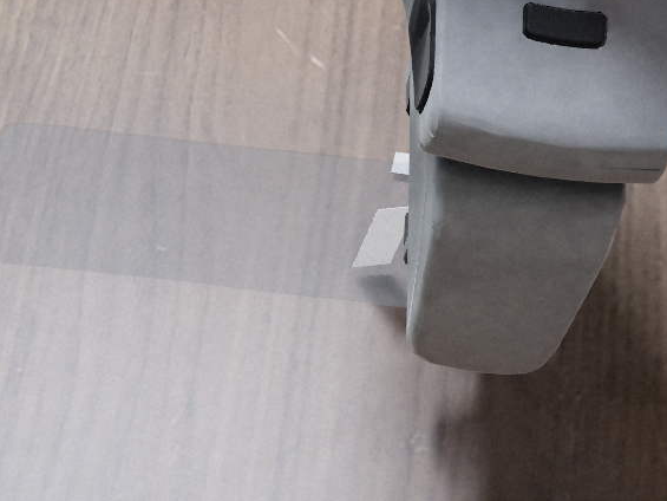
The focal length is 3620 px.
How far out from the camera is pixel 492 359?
3.130ft

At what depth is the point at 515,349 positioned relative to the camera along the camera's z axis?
0.95 meters

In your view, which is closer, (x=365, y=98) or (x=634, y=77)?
(x=634, y=77)

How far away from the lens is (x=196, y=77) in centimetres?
115.7

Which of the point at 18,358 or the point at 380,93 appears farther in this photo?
the point at 380,93

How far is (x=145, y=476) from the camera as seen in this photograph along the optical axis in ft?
3.42

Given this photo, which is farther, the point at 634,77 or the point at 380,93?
the point at 380,93

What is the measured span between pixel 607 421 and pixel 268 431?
0.10 meters

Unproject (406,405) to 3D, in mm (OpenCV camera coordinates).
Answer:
(21, 45, 1059)

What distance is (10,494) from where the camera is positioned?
104.0 centimetres

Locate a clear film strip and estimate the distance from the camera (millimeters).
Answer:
(176,196), 1116 millimeters

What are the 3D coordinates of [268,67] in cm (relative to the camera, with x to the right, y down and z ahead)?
(-2.1, -5.8, 116.0)

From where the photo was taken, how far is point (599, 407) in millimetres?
1057

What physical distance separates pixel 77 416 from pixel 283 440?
0.202 ft

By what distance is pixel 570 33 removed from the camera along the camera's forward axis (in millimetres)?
900

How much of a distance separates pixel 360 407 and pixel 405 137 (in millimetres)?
113

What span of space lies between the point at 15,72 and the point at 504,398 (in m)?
0.21

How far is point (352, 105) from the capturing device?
3.762 ft
